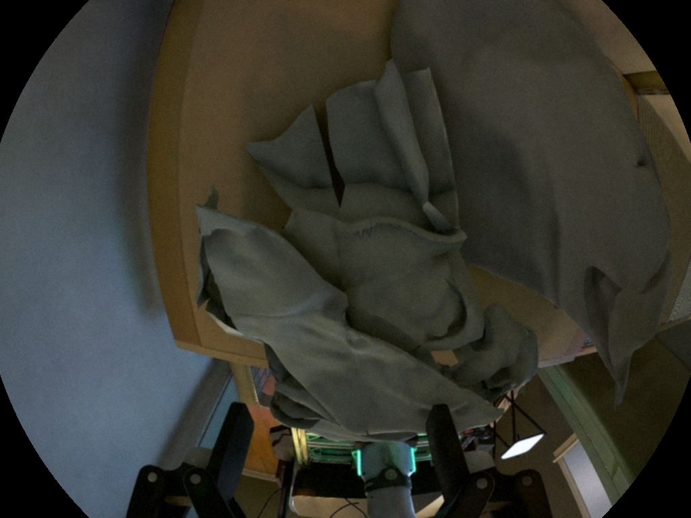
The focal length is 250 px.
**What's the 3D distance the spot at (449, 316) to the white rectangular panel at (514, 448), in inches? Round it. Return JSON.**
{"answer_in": 72}

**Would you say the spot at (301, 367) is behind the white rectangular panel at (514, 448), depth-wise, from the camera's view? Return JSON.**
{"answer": false}

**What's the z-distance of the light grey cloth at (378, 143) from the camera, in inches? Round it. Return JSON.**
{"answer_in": 6}

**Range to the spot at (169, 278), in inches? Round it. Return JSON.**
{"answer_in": 9}

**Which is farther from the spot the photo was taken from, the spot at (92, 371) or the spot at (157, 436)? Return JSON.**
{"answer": "spot at (157, 436)"}

